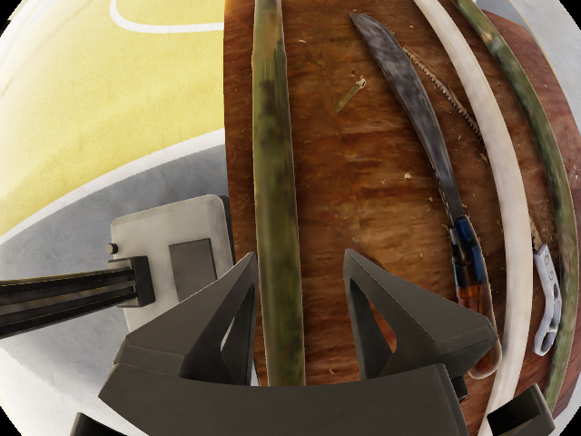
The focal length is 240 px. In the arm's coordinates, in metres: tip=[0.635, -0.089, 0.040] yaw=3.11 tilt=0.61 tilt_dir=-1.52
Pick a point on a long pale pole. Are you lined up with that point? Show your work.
Long pale pole: at (505, 188)
Going straight down, the gripper lands at: (302, 254)
Offset right in the picture ≈ 0.161 m
Offset up in the picture ≈ 0.039 m
Picture right, in the arm's axes = (cos(yaw), sin(yaw)) = (cos(3.11), sin(3.11)) = (-1.000, 0.032)
Picture up, in the arm's axes = (-sin(yaw), cos(yaw)) = (-0.032, -1.000)
Move = offset right × picture right + offset up × picture up = 0.161 × (-1.000, 0.032) + 0.039 × (-0.032, -1.000) = (-0.162, -0.034) m
Target = tip + move = (0.635, -0.089) + (-0.162, -0.034) = (0.473, -0.123) m
Distance to move = √((-0.162)² + (-0.034)²) = 0.166 m
Lined up (within 0.02 m)? 0.166 ≥ 0.02, so no
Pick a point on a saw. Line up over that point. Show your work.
Saw: at (540, 251)
Going straight down, the gripper lands at: (302, 254)
Offset right in the picture ≈ 0.234 m
Offset up in the picture ≈ -0.018 m
Picture right, in the arm's axes = (cos(yaw), sin(yaw)) = (cos(3.11), sin(3.11)) = (-1.000, 0.032)
Picture up, in the arm's axes = (-sin(yaw), cos(yaw)) = (-0.032, -1.000)
Move = offset right × picture right + offset up × picture up = 0.234 × (-1.000, 0.032) + (-0.018) × (-0.032, -1.000) = (-0.233, 0.025) m
Target = tip + move = (0.635, -0.089) + (-0.233, 0.025) = (0.402, -0.064) m
Distance to move = √((-0.233)² + 0.025²) = 0.234 m
Lined up before moving (within 0.02 m)? 0.234 ≥ 0.02, so no
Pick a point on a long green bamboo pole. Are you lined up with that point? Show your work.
Long green bamboo pole: at (556, 183)
Going straight down, the gripper lands at: (302, 254)
Offset right in the picture ≈ 0.267 m
Offset up in the picture ≈ 0.047 m
Picture right, in the arm's axes = (cos(yaw), sin(yaw)) = (cos(3.11), sin(3.11)) = (-1.000, 0.032)
Picture up, in the arm's axes = (-sin(yaw), cos(yaw)) = (-0.032, -1.000)
Move = offset right × picture right + offset up × picture up = 0.267 × (-1.000, 0.032) + 0.047 × (-0.032, -1.000) = (-0.269, -0.038) m
Target = tip + move = (0.635, -0.089) + (-0.269, -0.038) = (0.366, -0.127) m
Distance to move = √((-0.269)² + (-0.038)²) = 0.272 m
Lined up (within 0.02 m)? 0.272 ≥ 0.02, so no
